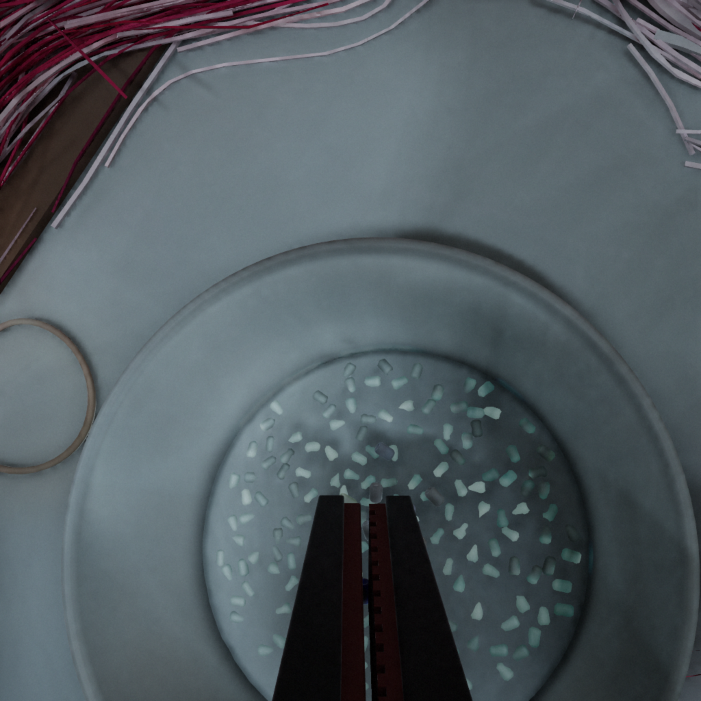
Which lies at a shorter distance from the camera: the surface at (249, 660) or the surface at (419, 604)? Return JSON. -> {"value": "surface at (419, 604)"}
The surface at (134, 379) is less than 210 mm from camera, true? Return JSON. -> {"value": true}
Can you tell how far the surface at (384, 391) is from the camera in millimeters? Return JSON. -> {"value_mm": 189}
